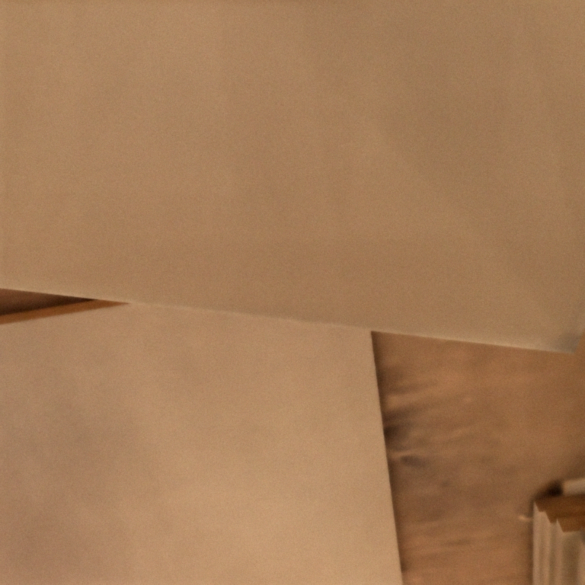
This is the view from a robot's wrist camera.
Distance of the spot at pixel column 154, row 384 relative to the spot at pixel column 161, row 86 in cm? Digits only.
29.5
Between the spot at pixel column 154, row 384 and the spot at pixel column 453, row 266, what's closest to the camera?
spot at pixel column 453, row 266
Give me the direct distance from the spot at pixel column 372, row 561 to the spot at pixel column 366, row 311. I need it in cm. Digits only.
38.2
What's the camera's distance to the spot at pixel column 372, row 561 in cm? Digits only.
41.2
The spot at pixel column 366, row 311 — depth in cm? Digits only.
7.3
Distance from the spot at pixel column 453, row 266 to the spot at pixel column 564, row 12 in cm? Digits only.
2.7
Tell me the distance between the camera and the spot at pixel column 535, row 227. I need it in cm. Digits only.
6.8
What depth would a depth sensor at the camera report for the spot at pixel column 564, row 12 in cm? Digits only.
5.8
